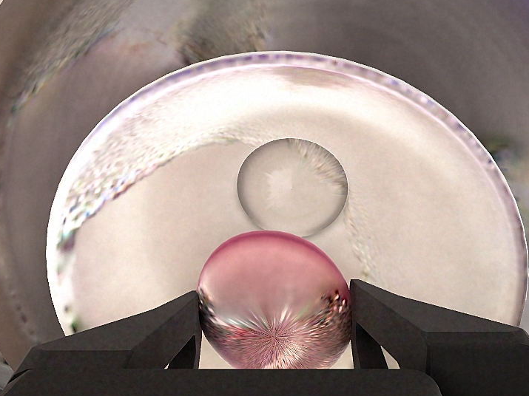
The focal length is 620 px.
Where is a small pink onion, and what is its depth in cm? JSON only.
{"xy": [282, 288], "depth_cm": 16.3}
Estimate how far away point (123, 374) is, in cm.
10.0
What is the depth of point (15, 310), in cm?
19.1
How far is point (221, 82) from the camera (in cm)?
16.4
